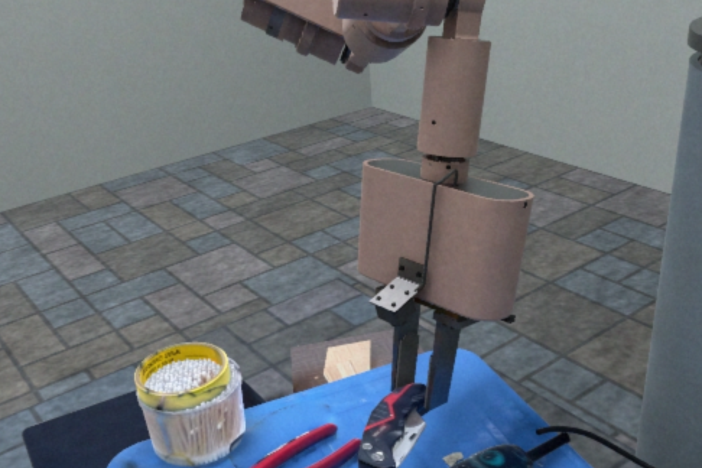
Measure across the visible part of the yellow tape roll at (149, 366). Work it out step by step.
Real size ≈ 8.6 cm
Edges: (135, 386), (229, 367)
Size in the image = √((229 − 135)² + (386 − 367)²) = 96 px
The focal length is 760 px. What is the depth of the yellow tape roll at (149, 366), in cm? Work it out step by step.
Depth = focal length × real size / size in the image = 760 × 8.6 / 96 = 68.1 cm
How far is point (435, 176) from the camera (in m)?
0.579
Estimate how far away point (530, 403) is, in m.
1.560
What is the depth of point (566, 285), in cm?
197.4
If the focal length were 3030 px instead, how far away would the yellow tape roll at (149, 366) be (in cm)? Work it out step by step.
Depth = focal length × real size / size in the image = 3030 × 8.6 / 96 = 271.4 cm
